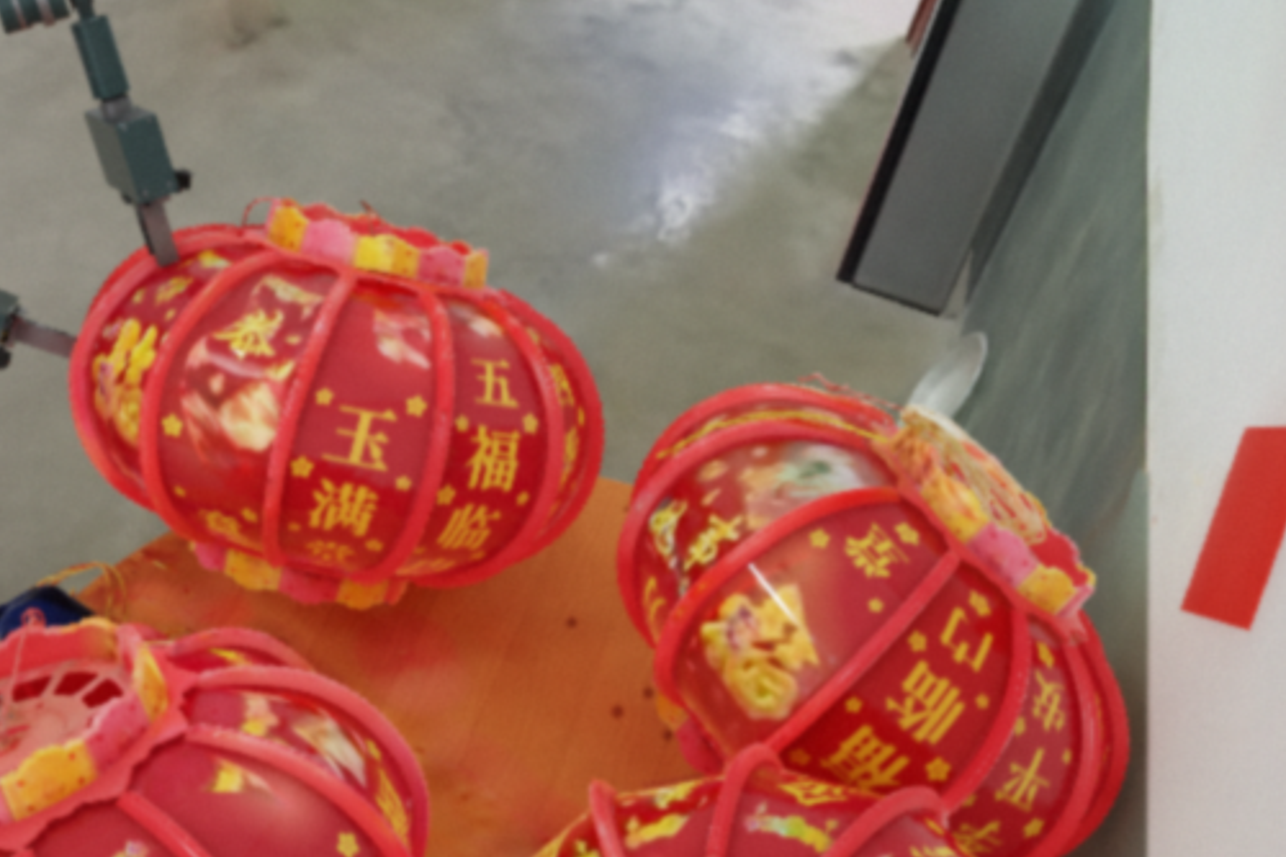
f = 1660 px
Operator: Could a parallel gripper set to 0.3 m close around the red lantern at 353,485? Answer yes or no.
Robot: no
